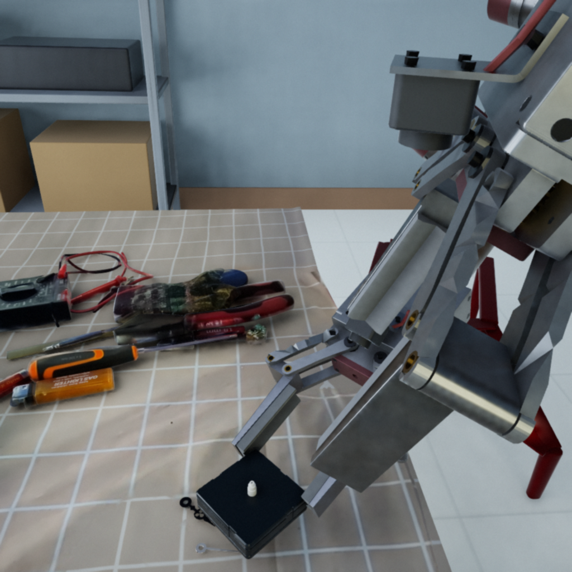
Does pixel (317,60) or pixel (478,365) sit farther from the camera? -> pixel (317,60)
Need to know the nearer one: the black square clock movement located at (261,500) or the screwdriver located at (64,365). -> black square clock movement
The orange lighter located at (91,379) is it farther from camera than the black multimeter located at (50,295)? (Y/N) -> N
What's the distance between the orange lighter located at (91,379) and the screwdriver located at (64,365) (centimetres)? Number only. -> 3.1
